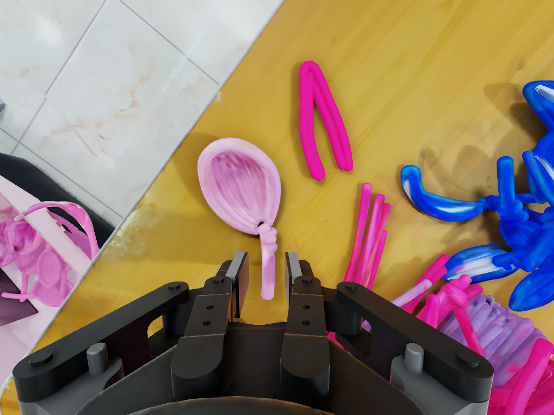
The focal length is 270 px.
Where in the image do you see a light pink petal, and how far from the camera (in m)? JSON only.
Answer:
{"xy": [237, 184], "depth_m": 0.174}

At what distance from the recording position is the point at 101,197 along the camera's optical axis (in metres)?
0.655

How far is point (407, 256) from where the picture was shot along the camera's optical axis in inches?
7.55

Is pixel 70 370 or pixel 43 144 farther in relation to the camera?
pixel 43 144

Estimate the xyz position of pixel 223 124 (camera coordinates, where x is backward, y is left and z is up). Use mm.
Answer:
(-174, 34, 53)

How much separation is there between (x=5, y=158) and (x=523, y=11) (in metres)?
0.815

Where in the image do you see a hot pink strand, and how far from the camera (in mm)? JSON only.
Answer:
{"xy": [374, 267], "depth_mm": 188}

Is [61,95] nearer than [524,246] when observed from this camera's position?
No

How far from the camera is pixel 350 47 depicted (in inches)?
6.53

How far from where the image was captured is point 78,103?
0.614 metres

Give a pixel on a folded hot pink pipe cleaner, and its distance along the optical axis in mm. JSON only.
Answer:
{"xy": [321, 96], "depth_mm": 166}

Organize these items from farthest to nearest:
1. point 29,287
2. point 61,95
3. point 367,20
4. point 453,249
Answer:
point 61,95
point 29,287
point 453,249
point 367,20

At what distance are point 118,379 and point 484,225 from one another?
0.221 m

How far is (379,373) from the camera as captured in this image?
0.098 metres

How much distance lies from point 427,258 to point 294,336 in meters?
0.155

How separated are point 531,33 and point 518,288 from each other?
6.09 inches

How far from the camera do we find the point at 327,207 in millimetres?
185

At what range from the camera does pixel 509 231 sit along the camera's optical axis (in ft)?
0.552

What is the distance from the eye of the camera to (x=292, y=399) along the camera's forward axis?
63 millimetres

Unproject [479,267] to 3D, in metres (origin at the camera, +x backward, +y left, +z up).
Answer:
(-0.179, -0.133, -0.039)
